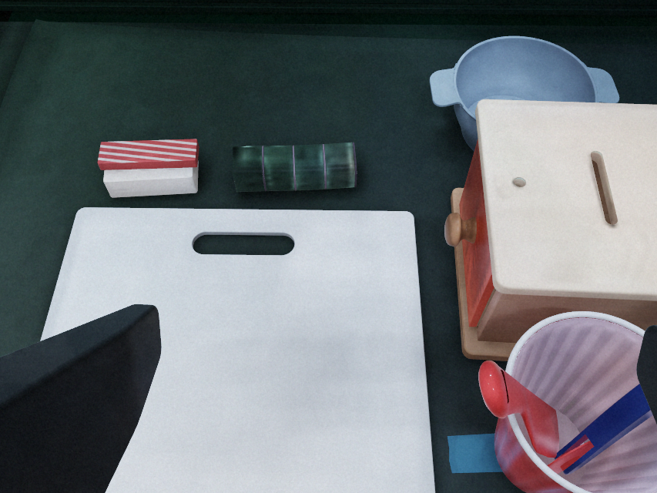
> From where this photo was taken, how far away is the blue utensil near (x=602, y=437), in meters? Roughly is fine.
0.33
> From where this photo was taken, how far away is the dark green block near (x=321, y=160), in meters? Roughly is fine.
0.49
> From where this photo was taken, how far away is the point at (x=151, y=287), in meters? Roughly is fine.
0.46
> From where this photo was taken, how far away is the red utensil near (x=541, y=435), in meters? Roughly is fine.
0.33
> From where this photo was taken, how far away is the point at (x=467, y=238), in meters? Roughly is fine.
0.43
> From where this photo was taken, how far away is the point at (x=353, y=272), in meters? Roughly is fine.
0.47
